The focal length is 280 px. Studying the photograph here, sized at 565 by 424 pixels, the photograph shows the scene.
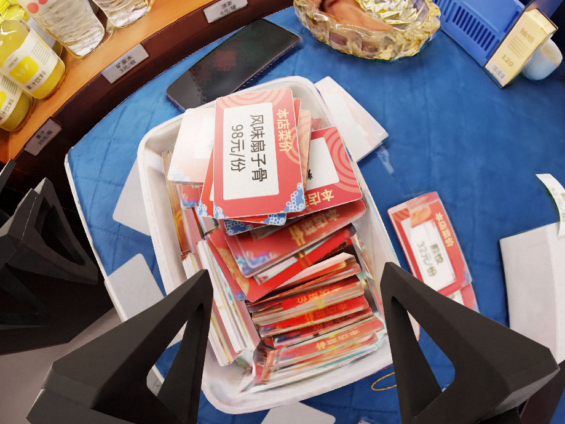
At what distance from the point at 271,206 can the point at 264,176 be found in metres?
0.019

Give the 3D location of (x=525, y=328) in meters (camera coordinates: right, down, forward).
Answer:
(0.238, 0.114, 0.179)

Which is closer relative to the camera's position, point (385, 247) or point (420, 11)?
point (385, 247)

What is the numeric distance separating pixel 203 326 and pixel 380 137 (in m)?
0.231

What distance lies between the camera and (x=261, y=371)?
197 mm

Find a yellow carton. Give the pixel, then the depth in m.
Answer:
(513,47), 0.215 m

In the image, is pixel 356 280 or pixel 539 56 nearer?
pixel 356 280

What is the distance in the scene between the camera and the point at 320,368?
0.170m

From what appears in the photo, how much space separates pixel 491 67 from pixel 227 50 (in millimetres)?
357

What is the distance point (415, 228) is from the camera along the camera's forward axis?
232mm

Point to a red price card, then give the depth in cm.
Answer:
(259, 129), 17.2 cm

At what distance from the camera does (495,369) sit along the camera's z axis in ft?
0.123

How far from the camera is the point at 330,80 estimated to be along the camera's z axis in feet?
0.892

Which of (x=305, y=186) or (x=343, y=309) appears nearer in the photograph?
(x=305, y=186)

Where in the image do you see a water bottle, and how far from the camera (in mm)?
[53,13], 182 mm

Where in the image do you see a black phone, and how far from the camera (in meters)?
(226, 61), 0.290 meters

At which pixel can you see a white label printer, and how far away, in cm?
[551,276], 15.0 cm

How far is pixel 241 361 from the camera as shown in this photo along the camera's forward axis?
208 mm

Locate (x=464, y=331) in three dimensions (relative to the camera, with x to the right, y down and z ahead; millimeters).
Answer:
(44, 29, 53)

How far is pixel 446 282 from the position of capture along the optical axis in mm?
219

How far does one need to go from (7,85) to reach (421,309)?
46.7 cm

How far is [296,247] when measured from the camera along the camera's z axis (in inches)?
6.66
